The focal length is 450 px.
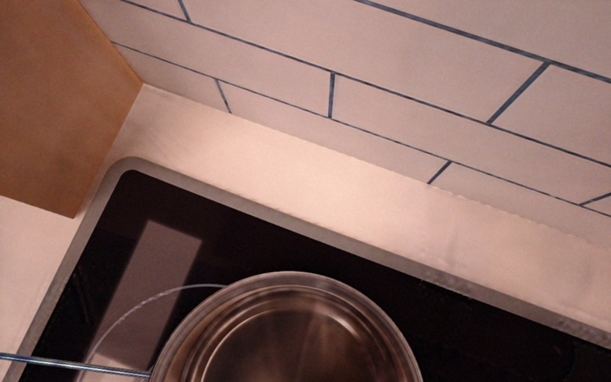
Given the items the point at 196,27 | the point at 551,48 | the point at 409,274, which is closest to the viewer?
the point at 551,48

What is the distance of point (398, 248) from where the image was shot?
0.202 metres

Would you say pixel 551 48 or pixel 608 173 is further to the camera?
pixel 608 173

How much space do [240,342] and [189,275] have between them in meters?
0.036

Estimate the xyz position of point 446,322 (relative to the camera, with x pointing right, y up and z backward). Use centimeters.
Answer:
(5.9, -5.5, -19.0)

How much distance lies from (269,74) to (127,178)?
9.0cm

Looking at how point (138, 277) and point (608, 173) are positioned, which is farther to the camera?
point (138, 277)

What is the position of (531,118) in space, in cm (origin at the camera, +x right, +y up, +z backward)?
(6.2, 2.0, -12.5)

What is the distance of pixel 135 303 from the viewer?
0.194 metres

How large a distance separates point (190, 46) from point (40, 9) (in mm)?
47

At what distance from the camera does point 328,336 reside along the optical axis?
0.187m

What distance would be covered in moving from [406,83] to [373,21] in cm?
2.7

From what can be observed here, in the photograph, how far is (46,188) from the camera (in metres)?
0.181

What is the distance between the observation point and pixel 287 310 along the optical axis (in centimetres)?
18.9

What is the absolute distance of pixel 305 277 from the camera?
0.166m

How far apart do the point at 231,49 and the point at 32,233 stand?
13.1cm

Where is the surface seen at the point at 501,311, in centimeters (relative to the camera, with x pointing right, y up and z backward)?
(8.3, -5.1, -19.1)

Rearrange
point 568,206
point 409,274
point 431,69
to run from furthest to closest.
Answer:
point 409,274 → point 568,206 → point 431,69

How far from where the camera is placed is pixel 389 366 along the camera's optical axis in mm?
184

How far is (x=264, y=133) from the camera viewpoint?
215mm

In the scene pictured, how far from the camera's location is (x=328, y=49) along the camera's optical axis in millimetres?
130

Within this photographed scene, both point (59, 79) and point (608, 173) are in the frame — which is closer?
point (608, 173)

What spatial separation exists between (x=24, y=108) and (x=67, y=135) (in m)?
0.028
